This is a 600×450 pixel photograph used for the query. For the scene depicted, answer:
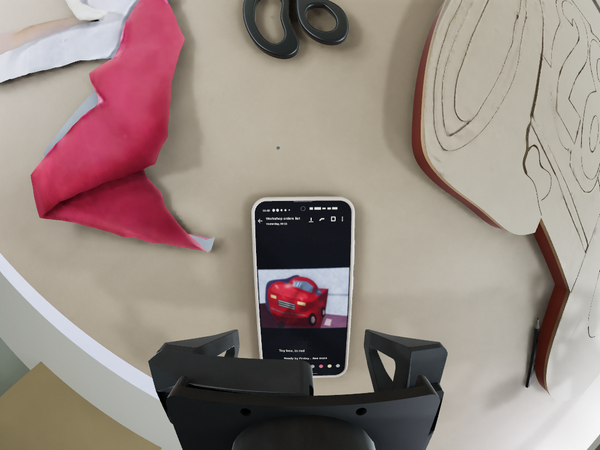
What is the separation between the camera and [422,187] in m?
0.220

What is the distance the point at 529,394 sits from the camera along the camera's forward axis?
0.835 feet

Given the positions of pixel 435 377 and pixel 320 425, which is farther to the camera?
pixel 435 377

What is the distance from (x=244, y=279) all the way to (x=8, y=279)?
0.370 meters

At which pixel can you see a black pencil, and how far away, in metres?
(529, 375), 0.242 metres

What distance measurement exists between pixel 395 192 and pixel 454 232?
6.8 cm

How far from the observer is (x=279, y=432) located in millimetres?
74

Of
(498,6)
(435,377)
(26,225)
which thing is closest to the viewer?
(435,377)

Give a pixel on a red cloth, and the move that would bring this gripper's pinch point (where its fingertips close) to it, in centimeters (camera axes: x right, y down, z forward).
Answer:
(121, 133), offset (-14.2, -15.2, -0.2)

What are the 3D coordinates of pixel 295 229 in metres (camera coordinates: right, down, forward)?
(-0.004, 0.003, 0.216)

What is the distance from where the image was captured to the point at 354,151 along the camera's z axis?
0.217 m

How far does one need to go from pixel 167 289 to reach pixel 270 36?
9.58 inches

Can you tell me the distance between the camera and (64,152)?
0.196 meters

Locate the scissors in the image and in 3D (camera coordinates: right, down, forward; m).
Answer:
[290,47], at (-0.008, -0.143, 0.197)

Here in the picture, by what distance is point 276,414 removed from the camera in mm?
82

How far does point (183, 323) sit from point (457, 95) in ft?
1.017

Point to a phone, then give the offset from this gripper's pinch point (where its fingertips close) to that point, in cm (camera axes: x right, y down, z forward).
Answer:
(300, 297), offset (-0.1, -2.1, 3.7)

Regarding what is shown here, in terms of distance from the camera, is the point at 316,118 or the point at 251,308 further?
the point at 251,308

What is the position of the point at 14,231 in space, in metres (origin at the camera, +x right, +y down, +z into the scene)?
(-0.372, 0.009, 0.233)

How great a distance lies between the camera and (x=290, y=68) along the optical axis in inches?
8.20

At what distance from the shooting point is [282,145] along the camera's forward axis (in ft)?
0.714
